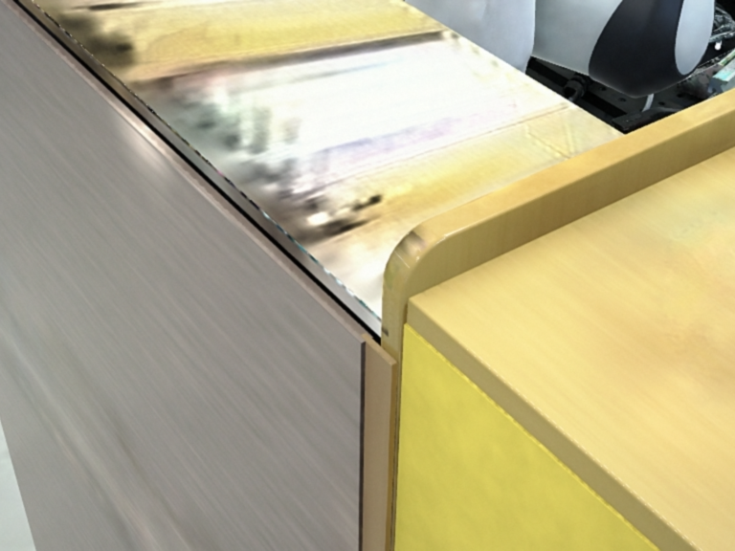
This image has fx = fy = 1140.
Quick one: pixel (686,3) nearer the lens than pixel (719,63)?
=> Yes.
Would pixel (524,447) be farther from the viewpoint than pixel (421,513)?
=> No.
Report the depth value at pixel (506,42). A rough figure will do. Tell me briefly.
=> 73 centimeters, roughly.
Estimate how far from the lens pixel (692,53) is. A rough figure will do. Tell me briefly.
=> Pixel (692,53) sits about 76 centimeters away.
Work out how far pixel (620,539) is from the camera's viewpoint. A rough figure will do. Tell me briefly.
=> It's 33 centimeters away.
